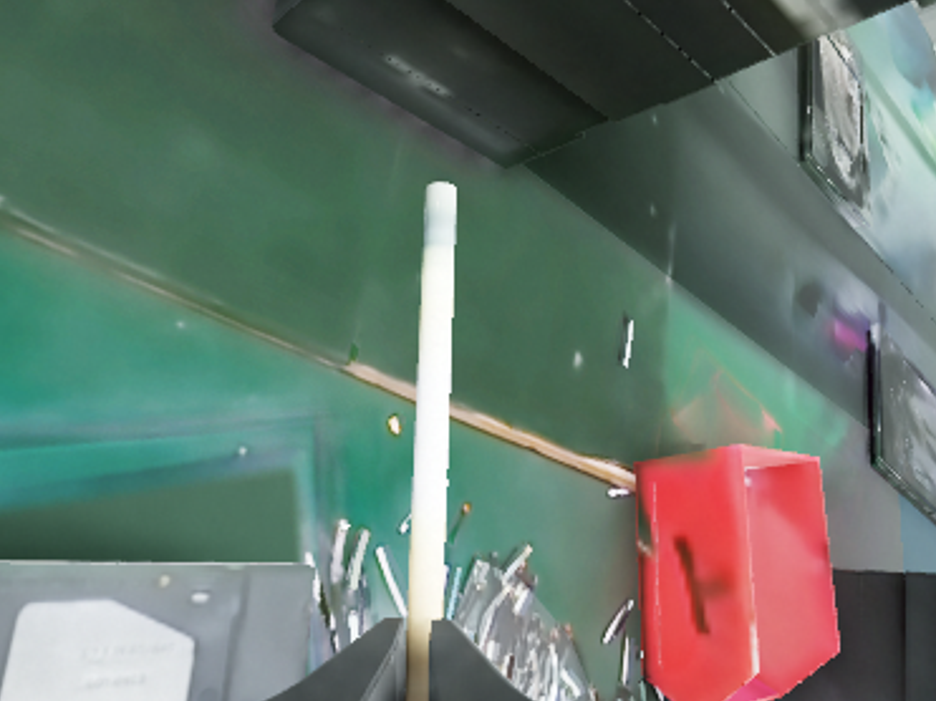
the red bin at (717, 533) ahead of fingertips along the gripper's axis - 27.3 cm
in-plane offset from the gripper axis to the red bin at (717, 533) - Right by 14.7 cm and down by 11.1 cm
